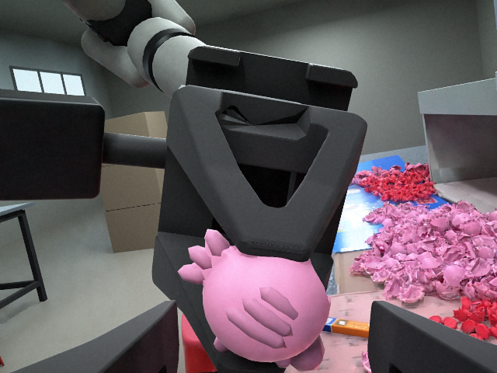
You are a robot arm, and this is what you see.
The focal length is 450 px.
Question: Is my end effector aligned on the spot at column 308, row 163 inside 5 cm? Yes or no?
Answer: Yes.

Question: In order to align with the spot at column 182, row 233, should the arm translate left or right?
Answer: Going by the photo, left.

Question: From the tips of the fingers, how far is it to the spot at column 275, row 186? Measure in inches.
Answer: About 3.7 in straight-line.

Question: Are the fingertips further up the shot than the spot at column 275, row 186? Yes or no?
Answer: No.

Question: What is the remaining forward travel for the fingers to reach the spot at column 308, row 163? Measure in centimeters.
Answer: Something like 5.6 cm.

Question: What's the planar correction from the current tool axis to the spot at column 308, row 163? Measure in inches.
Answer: The gripper should go 0.6 in right and 0.9 in up.

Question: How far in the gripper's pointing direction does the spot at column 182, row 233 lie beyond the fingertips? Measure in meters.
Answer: Approximately 0.071 m.

